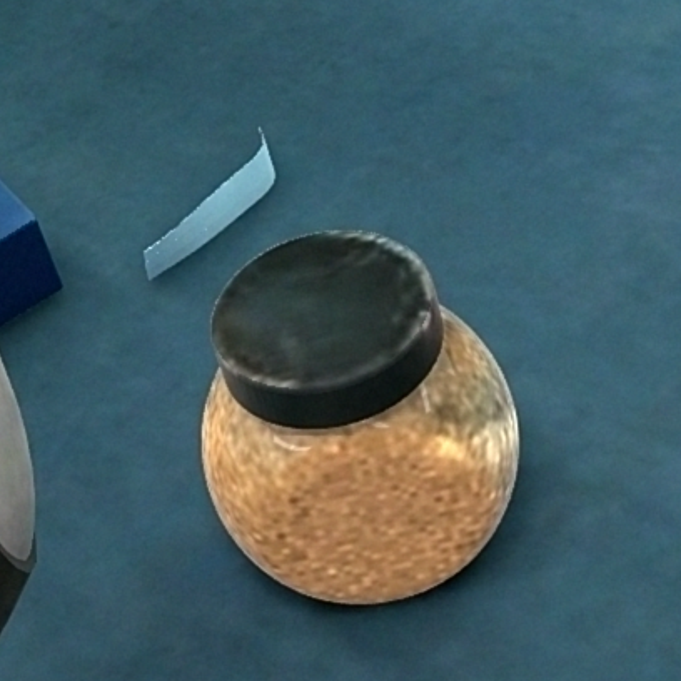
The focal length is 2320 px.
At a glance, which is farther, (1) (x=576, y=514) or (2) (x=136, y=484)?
(2) (x=136, y=484)

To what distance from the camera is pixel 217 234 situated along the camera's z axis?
0.832 m

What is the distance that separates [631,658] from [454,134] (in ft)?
0.819

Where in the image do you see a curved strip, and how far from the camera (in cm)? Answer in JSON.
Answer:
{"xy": [221, 214], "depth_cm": 82.9}

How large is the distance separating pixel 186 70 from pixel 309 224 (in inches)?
4.50

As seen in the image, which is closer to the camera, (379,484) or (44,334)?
(379,484)

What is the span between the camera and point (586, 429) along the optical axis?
72.9cm

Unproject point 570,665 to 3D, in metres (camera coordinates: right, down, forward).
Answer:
(0.066, 0.093, 0.666)

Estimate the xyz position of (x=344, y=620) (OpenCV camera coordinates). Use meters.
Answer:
(0.001, 0.083, 0.695)

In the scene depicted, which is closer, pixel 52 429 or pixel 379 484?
pixel 379 484

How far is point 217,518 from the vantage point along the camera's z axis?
73.4cm

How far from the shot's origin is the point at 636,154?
817 mm

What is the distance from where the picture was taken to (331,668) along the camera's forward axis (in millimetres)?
683

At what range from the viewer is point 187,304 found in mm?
809

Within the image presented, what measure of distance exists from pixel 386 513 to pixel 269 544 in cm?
3.5

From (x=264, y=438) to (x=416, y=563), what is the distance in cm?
6.4

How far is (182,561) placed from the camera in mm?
724

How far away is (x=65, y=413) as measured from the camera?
78.2 centimetres
